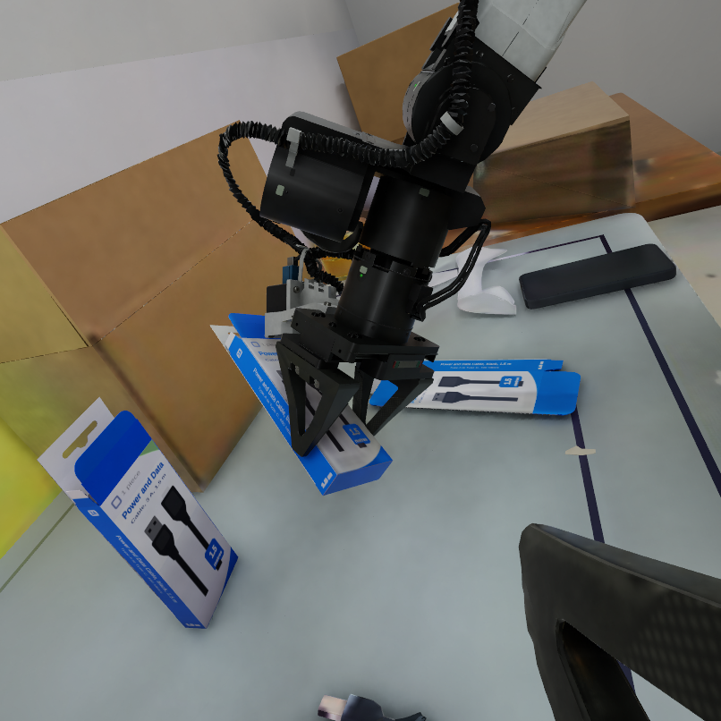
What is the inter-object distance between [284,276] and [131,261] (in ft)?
0.633

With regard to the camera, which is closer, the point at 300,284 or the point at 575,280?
the point at 300,284

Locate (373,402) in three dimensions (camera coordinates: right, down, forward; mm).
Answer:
(13, 46, 557)

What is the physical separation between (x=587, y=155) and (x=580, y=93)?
279mm

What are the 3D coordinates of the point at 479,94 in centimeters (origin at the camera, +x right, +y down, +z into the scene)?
(6.3, -14.2, 24.8)

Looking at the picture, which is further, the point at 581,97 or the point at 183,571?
the point at 581,97

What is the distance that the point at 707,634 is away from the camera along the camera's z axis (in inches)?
1.68

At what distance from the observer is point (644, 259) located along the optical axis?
585 millimetres

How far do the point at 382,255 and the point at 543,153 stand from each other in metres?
0.542

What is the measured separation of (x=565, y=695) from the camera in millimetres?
68

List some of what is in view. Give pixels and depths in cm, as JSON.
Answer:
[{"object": "flat carton", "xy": [512, 386], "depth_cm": 49.7}, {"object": "black phone", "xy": [581, 276], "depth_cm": 60.4}]

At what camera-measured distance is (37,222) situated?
1.335 feet

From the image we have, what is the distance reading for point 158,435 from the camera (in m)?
0.501

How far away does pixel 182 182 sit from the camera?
55.9 cm

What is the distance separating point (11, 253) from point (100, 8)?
745 millimetres

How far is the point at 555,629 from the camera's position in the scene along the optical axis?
0.230 feet

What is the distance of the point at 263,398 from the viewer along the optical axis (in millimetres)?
387

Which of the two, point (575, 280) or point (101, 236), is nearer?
point (101, 236)
